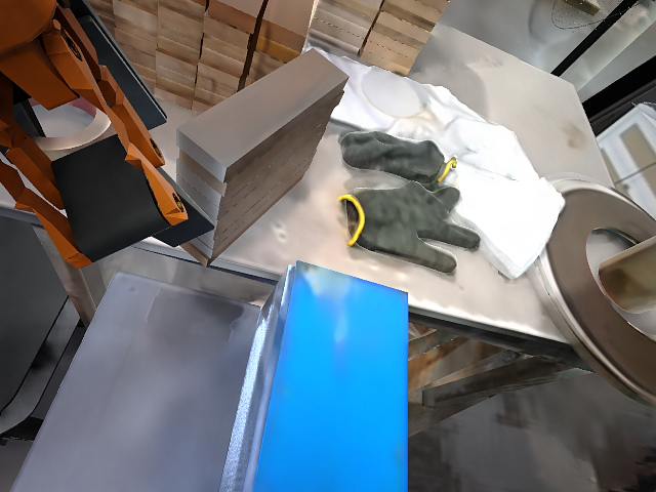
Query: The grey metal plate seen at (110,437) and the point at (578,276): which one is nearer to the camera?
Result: The grey metal plate seen at (110,437)
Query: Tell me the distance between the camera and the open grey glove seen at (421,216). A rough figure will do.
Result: 52 centimetres
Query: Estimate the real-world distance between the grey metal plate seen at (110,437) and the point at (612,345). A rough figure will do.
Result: 59 centimetres
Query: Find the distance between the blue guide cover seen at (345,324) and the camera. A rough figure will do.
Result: 29 centimetres
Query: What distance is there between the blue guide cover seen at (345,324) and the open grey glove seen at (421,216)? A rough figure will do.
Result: 28 centimetres
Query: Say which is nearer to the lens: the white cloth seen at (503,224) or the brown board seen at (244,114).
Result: The brown board
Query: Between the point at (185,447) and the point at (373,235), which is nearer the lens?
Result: The point at (185,447)
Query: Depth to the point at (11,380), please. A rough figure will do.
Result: 67 centimetres
